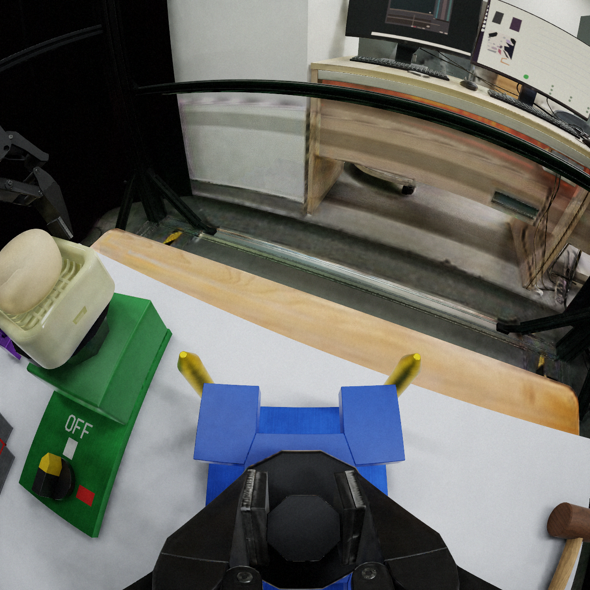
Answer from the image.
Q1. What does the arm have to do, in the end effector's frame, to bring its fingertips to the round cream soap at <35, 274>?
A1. left 171 mm / up 84 mm / forward 56 mm

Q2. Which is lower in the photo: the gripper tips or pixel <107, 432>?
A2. the gripper tips

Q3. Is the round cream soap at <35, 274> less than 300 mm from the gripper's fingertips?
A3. yes

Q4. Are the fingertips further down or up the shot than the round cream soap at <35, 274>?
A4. down

